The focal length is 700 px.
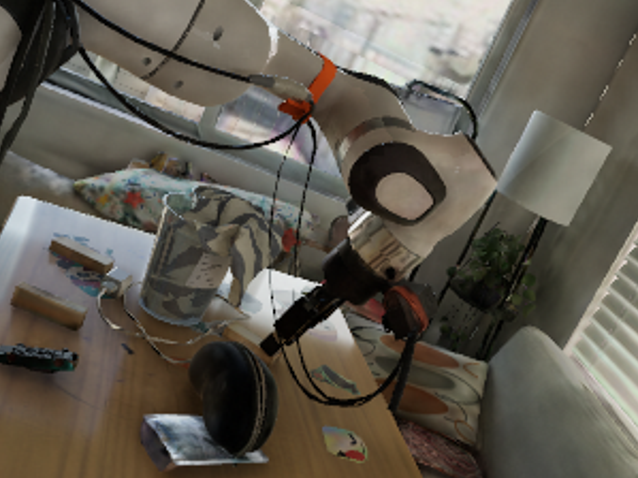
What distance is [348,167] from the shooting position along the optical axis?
0.714 meters

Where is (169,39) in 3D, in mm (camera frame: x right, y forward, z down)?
(-116, 562, -157)

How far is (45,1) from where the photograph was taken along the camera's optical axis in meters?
0.475

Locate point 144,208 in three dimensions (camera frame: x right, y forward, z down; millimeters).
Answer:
(-493, 2053, -89)

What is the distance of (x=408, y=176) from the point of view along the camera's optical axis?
2.292ft

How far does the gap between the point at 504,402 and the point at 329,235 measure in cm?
85.3

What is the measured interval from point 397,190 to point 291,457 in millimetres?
296

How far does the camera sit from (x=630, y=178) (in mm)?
2132

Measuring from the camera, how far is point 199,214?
91.5cm

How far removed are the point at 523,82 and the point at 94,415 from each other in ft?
6.888

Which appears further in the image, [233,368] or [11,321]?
[11,321]

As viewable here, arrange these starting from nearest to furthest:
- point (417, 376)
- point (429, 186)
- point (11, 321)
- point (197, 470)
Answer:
point (197, 470) → point (429, 186) → point (11, 321) → point (417, 376)

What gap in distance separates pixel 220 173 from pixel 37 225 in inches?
57.29

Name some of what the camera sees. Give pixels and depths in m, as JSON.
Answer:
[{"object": "transparent container", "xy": [199, 269], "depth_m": 0.853}, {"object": "wooden block", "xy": [75, 319], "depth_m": 0.780}, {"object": "striped cloth", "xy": [235, 229], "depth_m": 0.827}, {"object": "small silvery packet", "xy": [163, 434], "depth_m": 0.653}, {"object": "black case", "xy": [233, 368], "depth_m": 0.689}, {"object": "shelf lamp", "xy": [557, 182], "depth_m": 2.080}]

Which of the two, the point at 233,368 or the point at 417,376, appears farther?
the point at 417,376

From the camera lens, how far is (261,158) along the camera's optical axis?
8.149 ft

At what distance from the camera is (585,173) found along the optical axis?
208.3 centimetres

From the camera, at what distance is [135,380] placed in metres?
0.745
